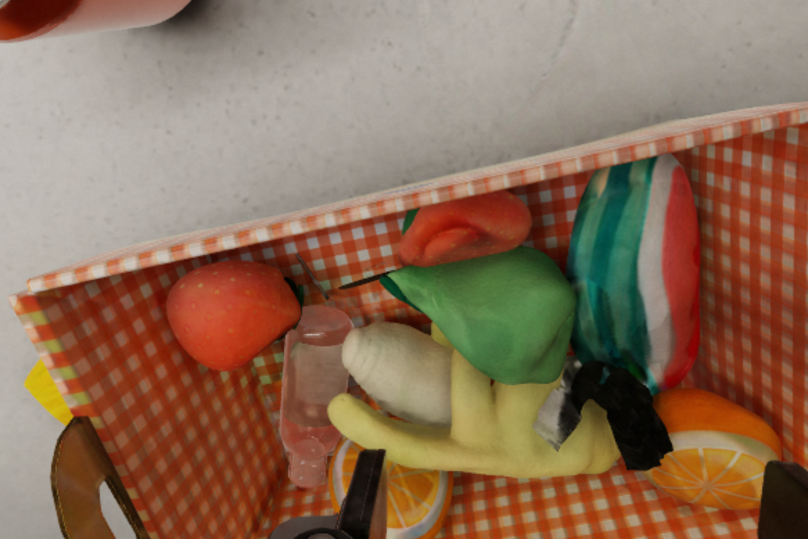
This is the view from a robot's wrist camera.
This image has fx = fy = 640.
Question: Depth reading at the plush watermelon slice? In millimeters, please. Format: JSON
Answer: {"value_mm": 234}

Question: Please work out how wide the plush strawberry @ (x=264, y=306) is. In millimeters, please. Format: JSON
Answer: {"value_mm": 50}

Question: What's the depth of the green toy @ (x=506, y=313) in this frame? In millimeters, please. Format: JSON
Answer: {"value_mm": 238}

